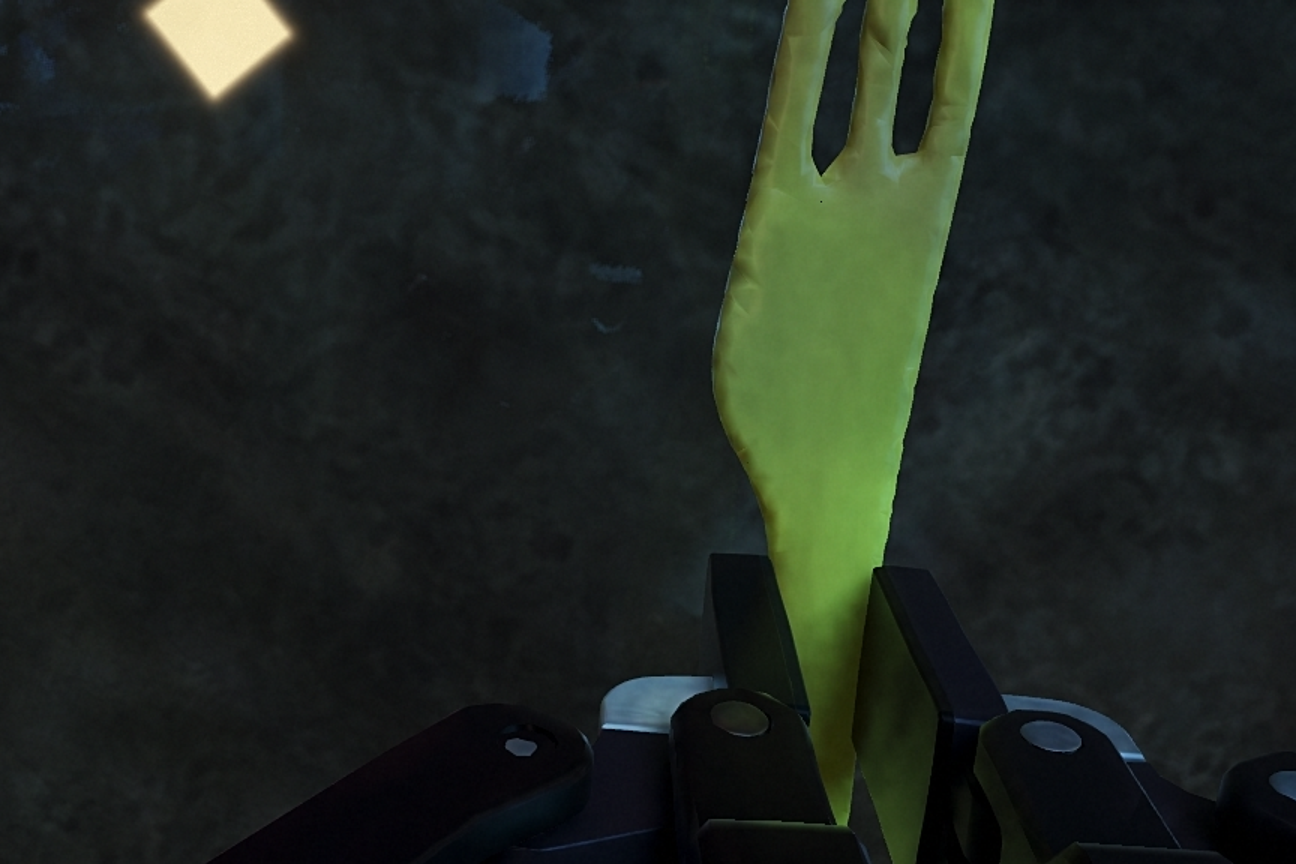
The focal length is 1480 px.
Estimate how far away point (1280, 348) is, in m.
0.22
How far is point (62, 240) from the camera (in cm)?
22.3
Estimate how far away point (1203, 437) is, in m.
0.23
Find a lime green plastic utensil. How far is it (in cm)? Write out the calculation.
Position in the image: (813, 305)
Opposite edges: (712, 375), (910, 411)
Size in the image = sqrt((910 - 712)^2 + (411 - 375)^2) = 201 px
True size ≈ 2.2 cm
Depth = focal length * true size / size in the image = 1480 * 2.2 / 201 = 16.2 cm
